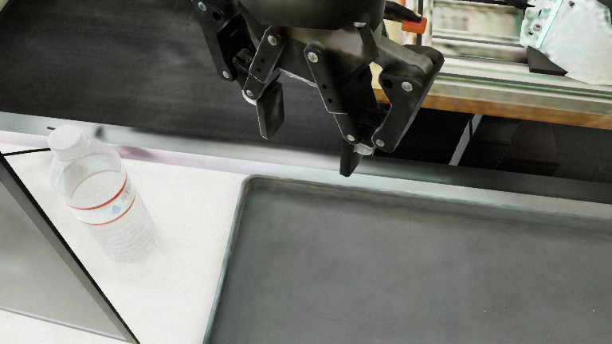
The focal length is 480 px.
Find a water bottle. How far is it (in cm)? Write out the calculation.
Position in the image: (96, 196)
Endpoints: (76, 217), (129, 175)
Apparent size = √((129 - 76)² + (217 - 175)²) = 68 px
Actual size ≈ 6.0 cm
Distance from the camera = focal length · actual size / apparent size = 480 · 6.0 / 68 = 42.4 cm
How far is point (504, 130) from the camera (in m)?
1.05
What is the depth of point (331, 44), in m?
0.24
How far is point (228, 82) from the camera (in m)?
1.70
